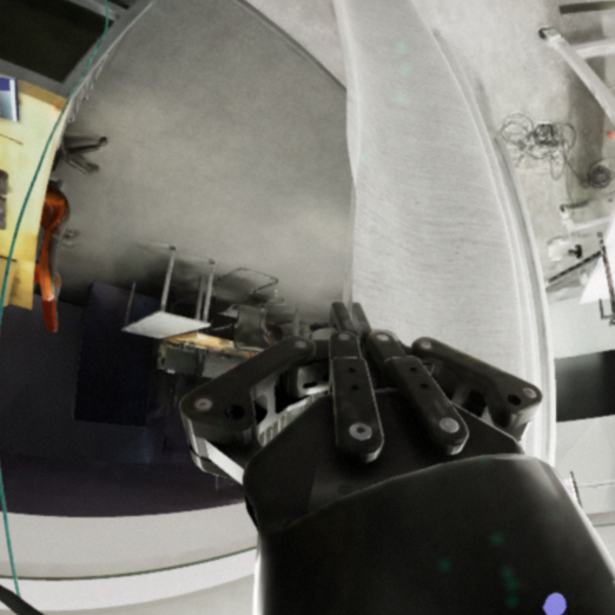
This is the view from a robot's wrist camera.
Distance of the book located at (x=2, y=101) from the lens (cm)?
Around 45.1 cm
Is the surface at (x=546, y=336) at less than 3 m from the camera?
Yes
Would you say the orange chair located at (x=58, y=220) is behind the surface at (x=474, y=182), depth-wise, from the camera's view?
Yes
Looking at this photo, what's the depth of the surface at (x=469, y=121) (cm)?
Around 31.1 cm
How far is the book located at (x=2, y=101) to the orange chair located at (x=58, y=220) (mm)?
Around 975 mm
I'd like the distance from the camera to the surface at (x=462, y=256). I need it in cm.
Around 25.4 cm
